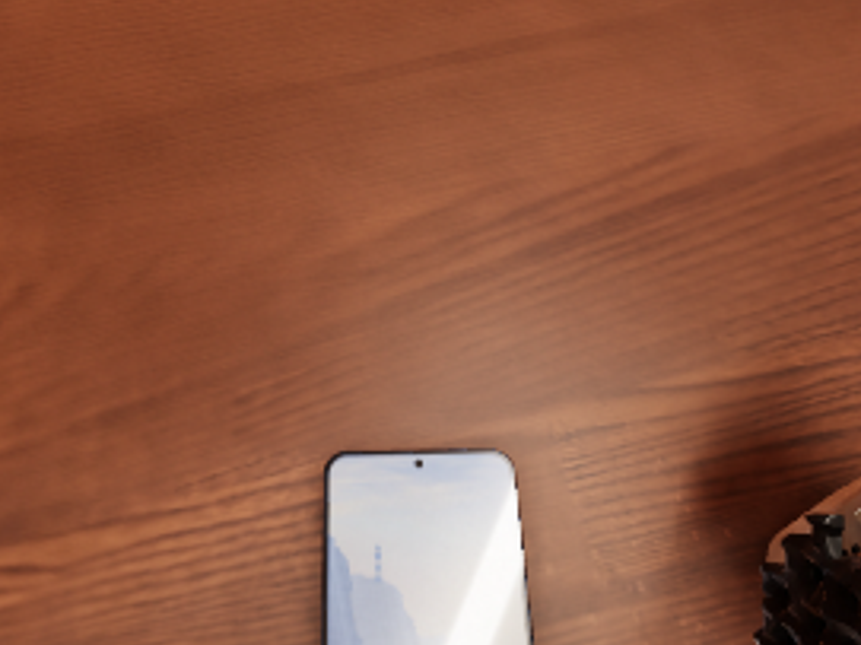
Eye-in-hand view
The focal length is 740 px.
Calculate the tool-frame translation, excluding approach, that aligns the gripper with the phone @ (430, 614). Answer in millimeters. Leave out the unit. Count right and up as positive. 28, -89
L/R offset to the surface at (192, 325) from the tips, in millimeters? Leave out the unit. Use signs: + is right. -72
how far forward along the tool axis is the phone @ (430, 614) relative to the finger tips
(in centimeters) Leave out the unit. 17.0
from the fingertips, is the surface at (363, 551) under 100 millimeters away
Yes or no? no
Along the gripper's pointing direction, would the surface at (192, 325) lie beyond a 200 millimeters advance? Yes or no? yes
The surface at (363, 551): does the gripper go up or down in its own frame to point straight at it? down
